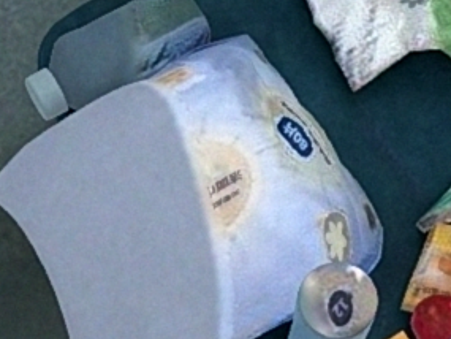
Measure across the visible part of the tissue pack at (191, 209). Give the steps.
True size ≈ 23.0 cm
Endpoints: (55, 291), (324, 131)
Apparent size = sqrt((324 - 55)^2 + (291 - 131)^2) = 313 px
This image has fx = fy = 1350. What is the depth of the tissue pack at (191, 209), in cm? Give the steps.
Distance from the camera = focal length * true size / apparent size = 1350 * 23.0 / 313 = 99.2 cm
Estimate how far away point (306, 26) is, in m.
1.116
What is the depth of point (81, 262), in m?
0.951
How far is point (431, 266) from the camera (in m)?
1.013
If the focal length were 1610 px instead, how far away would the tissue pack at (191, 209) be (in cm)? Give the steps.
Distance from the camera = focal length * true size / apparent size = 1610 * 23.0 / 313 = 118.3 cm
